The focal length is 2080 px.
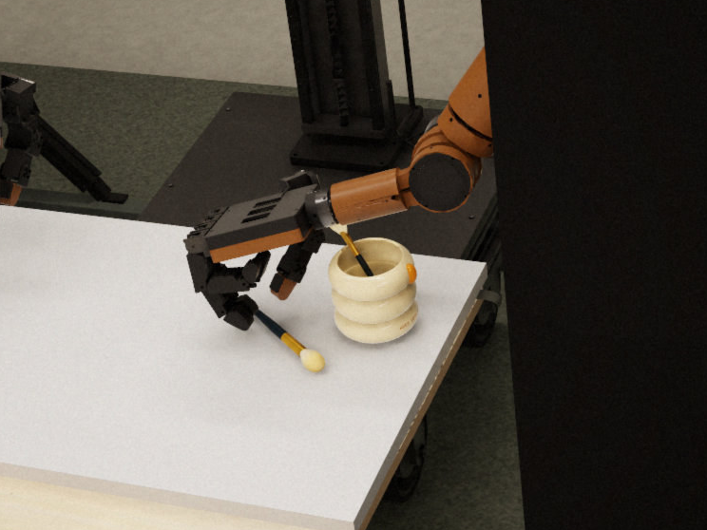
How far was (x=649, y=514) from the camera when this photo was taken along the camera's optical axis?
3.660 ft

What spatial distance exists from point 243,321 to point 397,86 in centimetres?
187.2

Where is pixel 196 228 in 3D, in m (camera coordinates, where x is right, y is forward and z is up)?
(-0.189, 2.498, 0.044)

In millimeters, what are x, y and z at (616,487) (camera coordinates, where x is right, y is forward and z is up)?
(140, 1112, -119)

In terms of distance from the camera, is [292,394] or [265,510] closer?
[265,510]

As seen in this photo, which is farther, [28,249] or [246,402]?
[28,249]

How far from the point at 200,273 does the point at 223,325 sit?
15.6 centimetres

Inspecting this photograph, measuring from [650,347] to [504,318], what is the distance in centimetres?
258.2

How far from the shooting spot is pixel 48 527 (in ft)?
7.776

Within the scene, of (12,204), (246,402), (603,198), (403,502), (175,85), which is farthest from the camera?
(175,85)

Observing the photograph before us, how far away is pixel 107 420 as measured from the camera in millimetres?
2485

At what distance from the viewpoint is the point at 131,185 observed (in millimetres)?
4126

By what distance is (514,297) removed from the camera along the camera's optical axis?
106.3 cm

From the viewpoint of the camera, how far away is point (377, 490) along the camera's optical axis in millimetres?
2358

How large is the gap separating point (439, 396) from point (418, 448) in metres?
0.298

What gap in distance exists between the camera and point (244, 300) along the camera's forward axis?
2581mm

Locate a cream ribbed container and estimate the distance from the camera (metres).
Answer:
(360, 307), 2.512 metres

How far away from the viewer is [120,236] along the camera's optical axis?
9.228 ft
